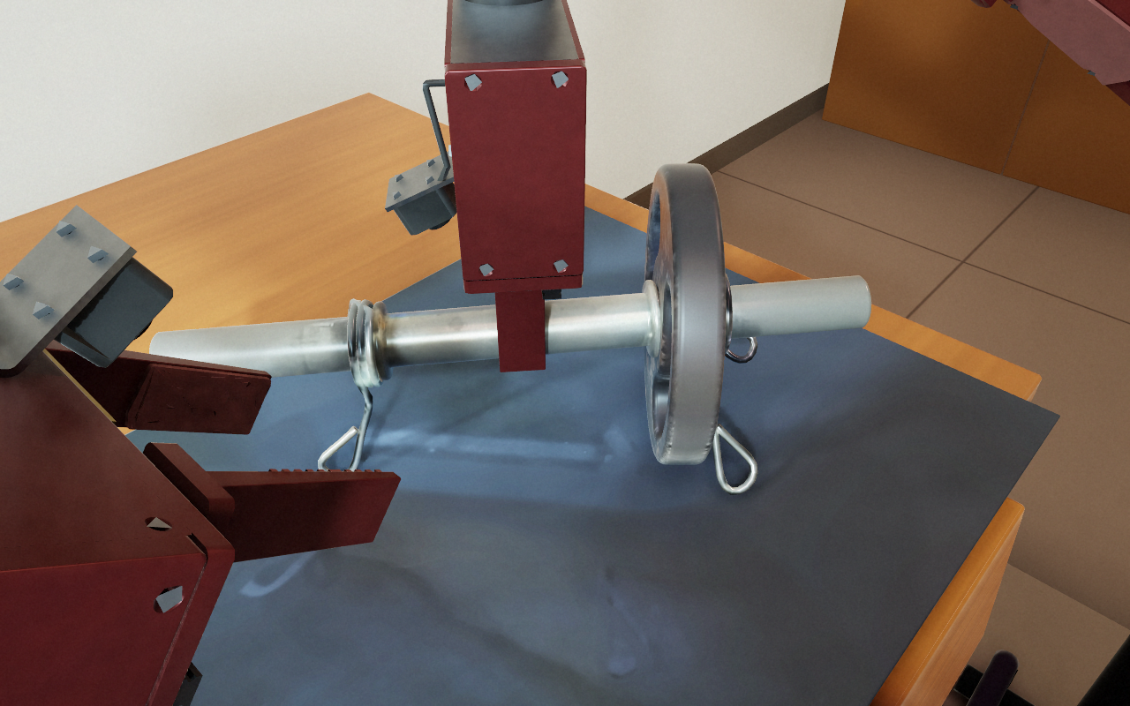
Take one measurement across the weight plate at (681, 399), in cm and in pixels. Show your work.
Physical span ≈ 13.9 cm
Opposite edges: (684, 163), (684, 465)
Apparent span = 465 - 163 = 302 px
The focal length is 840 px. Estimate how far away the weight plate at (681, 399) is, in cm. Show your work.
Depth = focal length × physical span / apparent span = 840 × 13.9 / 302 = 38.7 cm
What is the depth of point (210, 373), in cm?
26.4
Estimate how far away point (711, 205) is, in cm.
36.6
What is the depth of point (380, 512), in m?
0.249
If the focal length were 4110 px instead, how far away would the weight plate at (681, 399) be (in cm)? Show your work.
Depth = focal length × physical span / apparent span = 4110 × 13.9 / 302 = 189.2 cm
